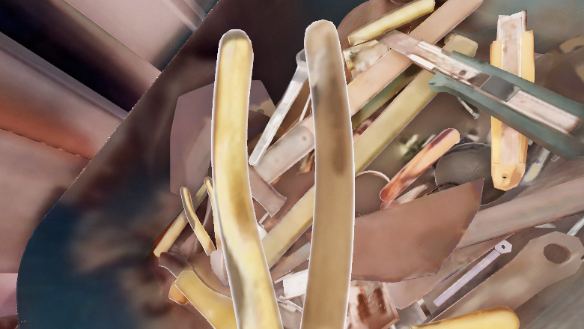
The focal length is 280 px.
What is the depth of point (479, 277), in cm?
23.8
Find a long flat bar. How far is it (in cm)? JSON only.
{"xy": [580, 201], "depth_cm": 20.2}
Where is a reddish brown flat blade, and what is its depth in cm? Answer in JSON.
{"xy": [404, 227], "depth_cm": 24.3}
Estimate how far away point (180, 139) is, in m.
0.320
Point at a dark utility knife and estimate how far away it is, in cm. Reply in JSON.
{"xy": [487, 81], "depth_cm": 23.3}
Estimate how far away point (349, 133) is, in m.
0.093
